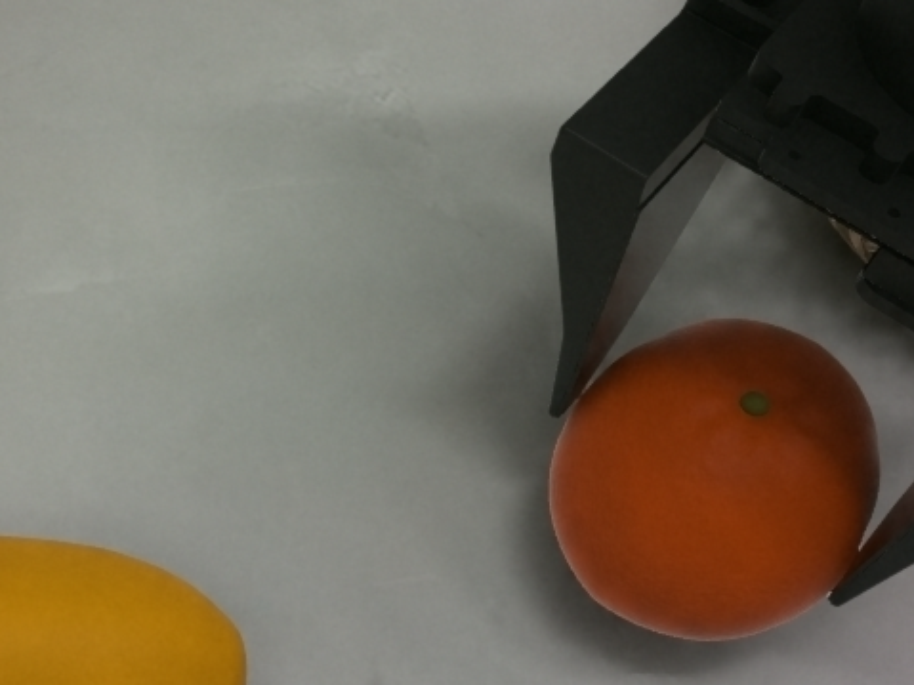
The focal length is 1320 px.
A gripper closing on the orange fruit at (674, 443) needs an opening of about 7.2 centimetres.
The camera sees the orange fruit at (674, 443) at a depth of 28.5 centimetres.
